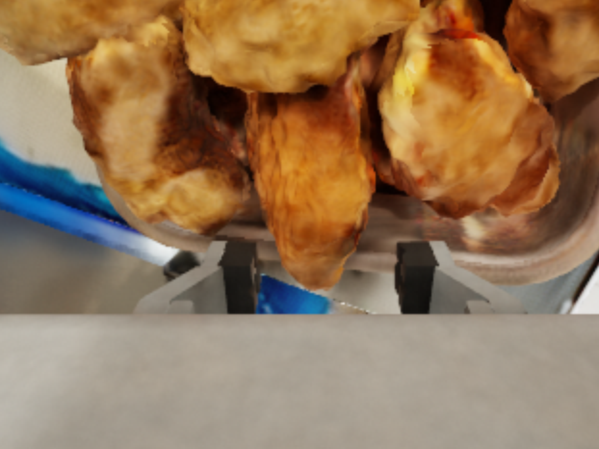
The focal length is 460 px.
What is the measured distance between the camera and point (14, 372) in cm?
8.6

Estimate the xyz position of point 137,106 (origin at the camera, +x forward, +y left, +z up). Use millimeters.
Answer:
(149, 52, 38)

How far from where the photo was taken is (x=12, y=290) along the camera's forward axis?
0.697 ft

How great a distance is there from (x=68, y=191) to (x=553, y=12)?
0.247 m

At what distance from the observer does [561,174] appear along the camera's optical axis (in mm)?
168

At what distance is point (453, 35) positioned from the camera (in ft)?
0.400

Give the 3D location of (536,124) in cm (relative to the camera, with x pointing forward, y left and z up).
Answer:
(13.9, -7.5, 3.2)

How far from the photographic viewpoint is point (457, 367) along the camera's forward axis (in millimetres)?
84

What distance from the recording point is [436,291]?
0.131 meters

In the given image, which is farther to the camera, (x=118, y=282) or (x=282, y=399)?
(x=118, y=282)

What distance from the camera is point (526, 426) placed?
0.238 feet

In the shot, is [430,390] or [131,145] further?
[131,145]

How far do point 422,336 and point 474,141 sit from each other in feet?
0.209

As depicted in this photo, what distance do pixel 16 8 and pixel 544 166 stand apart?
169 millimetres

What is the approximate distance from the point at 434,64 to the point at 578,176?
0.266 ft

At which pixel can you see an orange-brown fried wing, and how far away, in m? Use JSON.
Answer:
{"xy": [318, 203], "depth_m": 0.157}

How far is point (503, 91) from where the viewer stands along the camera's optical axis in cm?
12.5

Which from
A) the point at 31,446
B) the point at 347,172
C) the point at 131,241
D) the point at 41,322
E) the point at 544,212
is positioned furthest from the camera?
the point at 131,241
